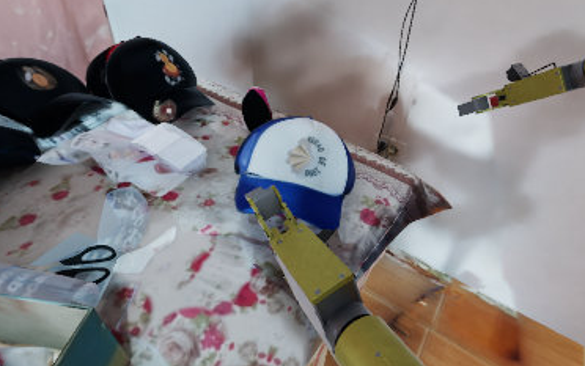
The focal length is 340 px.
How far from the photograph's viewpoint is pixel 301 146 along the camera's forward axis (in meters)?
0.54

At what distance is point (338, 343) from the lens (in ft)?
0.84

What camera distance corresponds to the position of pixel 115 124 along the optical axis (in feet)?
2.35

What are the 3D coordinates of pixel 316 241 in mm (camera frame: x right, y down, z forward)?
(24, 54, 316)

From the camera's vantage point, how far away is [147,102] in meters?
0.78

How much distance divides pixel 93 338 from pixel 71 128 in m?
0.52

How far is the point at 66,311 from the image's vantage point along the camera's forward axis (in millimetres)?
336

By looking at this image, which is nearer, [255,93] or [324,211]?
[324,211]

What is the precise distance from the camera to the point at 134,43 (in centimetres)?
76.7

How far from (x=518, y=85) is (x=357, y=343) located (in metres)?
0.53

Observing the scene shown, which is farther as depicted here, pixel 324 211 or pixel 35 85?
pixel 35 85

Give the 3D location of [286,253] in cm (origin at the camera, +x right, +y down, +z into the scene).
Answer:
(-0.4, 6.5, 31.6)

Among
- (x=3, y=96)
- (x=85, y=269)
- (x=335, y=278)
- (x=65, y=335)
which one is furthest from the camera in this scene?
(x=3, y=96)

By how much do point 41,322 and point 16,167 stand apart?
1.244ft

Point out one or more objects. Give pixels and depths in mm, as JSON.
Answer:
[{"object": "translucent strip", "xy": [128, 263], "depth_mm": 511}, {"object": "clear plastic sheet", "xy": [123, 206], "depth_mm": 586}, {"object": "white package", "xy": [175, 145], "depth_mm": 664}]

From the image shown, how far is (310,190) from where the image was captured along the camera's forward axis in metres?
0.53

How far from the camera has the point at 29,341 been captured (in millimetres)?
418

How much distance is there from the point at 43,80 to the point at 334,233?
2.258 ft
